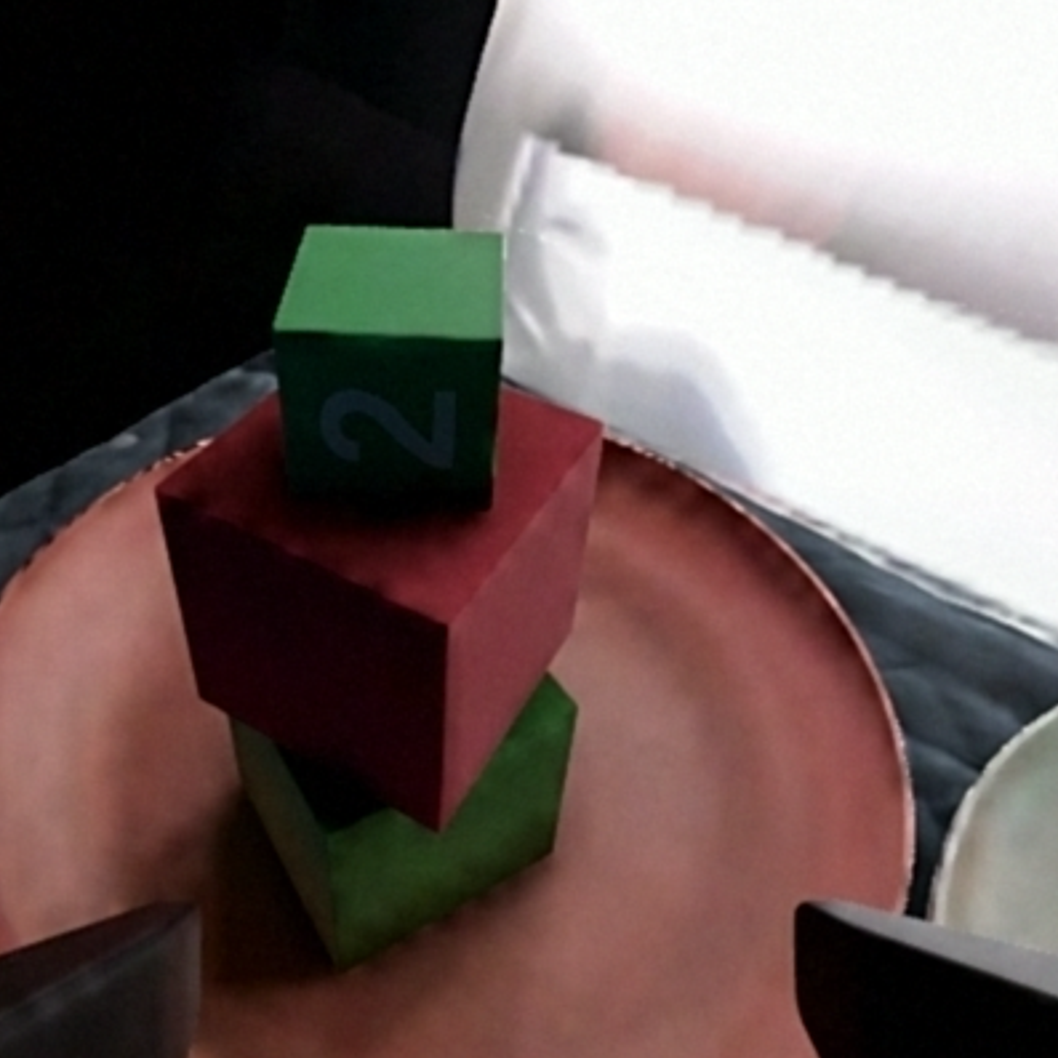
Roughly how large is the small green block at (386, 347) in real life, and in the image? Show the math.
Physical size: about 3.9 cm
Endpoints: (379, 505), (393, 229)
Size in the image = sqrt((393 - 379)^2 + (505 - 229)^2) = 276 px
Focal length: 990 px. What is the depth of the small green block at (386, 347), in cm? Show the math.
Distance = focal length * physical size / size in the image = 990 * 3.9 / 276 = 14.0 cm
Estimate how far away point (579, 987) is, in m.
0.185
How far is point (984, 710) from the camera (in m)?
0.239
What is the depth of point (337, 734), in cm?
15.4
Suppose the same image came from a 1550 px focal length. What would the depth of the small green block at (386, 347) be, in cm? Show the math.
Distance = focal length * physical size / size in the image = 1550 * 3.9 / 276 = 21.9 cm
